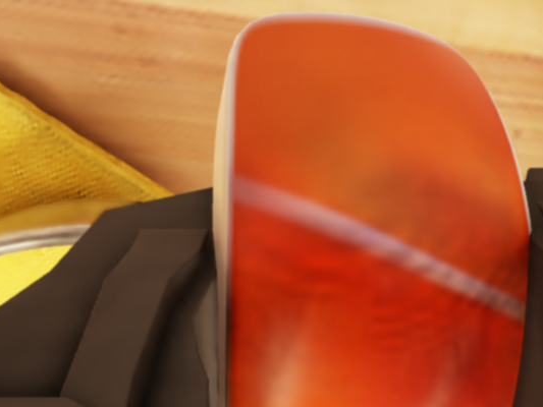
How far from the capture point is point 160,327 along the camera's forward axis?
1.98 inches

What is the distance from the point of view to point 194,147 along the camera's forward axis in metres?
0.170

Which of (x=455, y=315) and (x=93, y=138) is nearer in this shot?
(x=455, y=315)

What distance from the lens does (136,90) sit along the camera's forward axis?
0.162 m

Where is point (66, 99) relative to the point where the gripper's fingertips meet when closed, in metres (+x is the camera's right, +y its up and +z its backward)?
(-0.054, 0.031, -0.080)

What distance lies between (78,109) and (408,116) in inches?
4.50

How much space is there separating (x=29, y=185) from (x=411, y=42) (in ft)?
0.359

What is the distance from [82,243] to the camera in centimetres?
6.4

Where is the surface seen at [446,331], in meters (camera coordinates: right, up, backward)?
(0.015, -0.011, -0.060)

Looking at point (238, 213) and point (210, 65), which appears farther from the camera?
point (210, 65)

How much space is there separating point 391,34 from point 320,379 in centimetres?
3.1

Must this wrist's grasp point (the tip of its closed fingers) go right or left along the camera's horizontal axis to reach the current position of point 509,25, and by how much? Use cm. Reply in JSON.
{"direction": "right", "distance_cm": 5.0}

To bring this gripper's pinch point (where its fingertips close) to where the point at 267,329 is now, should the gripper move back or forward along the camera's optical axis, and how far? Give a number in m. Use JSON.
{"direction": "back", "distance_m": 0.019}

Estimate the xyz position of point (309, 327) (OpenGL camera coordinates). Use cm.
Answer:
(0.3, -1.0, -5.9)

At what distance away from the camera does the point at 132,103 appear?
0.534 feet

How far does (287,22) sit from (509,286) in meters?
0.030

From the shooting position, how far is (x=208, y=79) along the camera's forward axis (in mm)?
164

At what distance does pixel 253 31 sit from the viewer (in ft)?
0.212

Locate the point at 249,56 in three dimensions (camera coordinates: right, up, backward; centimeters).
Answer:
(-0.2, 1.3, -6.3)

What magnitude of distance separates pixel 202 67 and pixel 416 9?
52 millimetres

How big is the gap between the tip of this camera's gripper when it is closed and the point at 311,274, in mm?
21

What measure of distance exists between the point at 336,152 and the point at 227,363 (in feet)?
0.066

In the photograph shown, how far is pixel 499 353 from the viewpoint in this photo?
0.063 m

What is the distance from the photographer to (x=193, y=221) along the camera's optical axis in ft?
0.221
